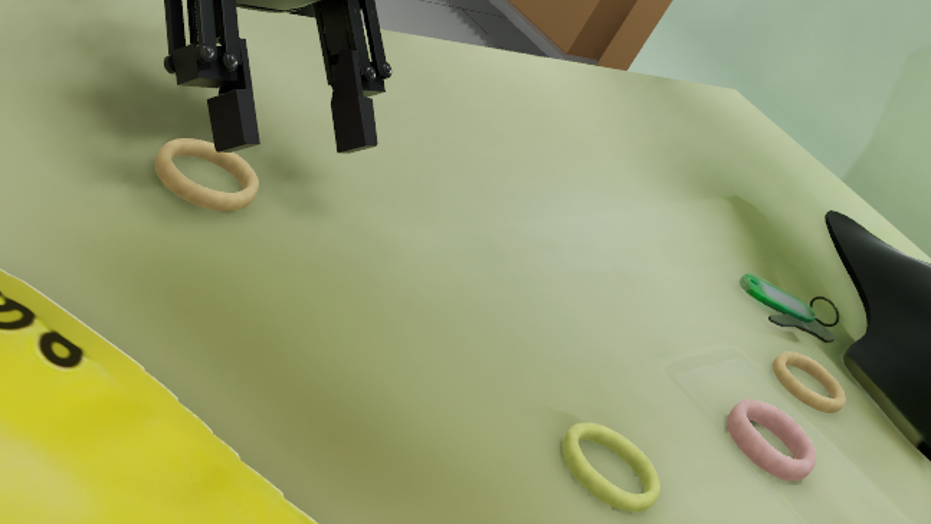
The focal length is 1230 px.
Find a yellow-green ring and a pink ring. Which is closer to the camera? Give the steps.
Yellow-green ring: pixel (651, 481), depth ≈ 44.9 cm
Pink ring: pixel (805, 464), depth ≈ 51.5 cm
Compare the depths: 44.9 < 51.5
Closer to the camera: yellow-green ring
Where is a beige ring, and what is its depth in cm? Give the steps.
Location: (161, 164)
Edges: (158, 152), (254, 197)
Span in the image = √((254 − 158)² + (197 − 152)²) = 106 px
Actual span ≈ 3.8 cm
Distance from the camera = focal length × actual span / span in the image = 1230 × 3.8 / 106 = 44.1 cm
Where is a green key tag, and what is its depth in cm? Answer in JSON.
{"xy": [774, 294], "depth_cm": 67.1}
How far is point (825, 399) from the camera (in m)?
0.587
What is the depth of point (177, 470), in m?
0.325
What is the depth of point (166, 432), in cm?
33.4
